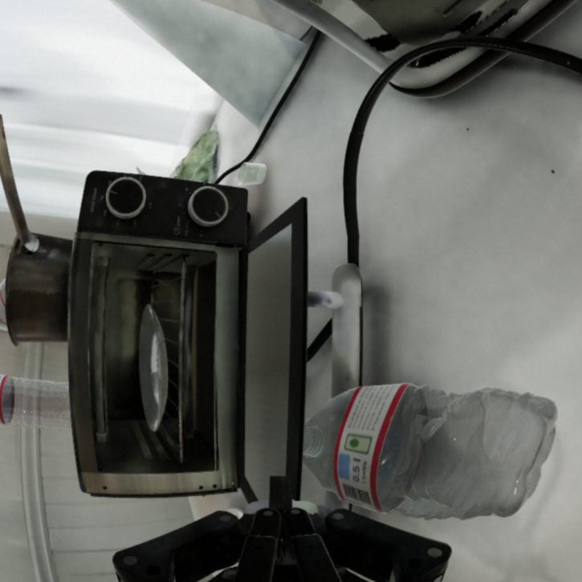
Camera distance of the black power cord at (547, 52)? Round it. Maybe 9cm.
Camera distance of the spot at (491, 537)? Round it. Maybe 12cm.
Camera distance of the white paper towel roll at (220, 14)? Round it. Maybe 24cm.
Camera distance of the saucepan at (47, 314)? Round it. Maybe 28cm.
Camera distance of the plate at (152, 401)? Round it. Maybe 41cm.
Camera distance of the water bottle at (482, 464)? Round it. Maybe 10cm.
How do the spot at (535, 251) and the spot at (187, 429) compare, which is closer to the camera? The spot at (535, 251) sits closer.
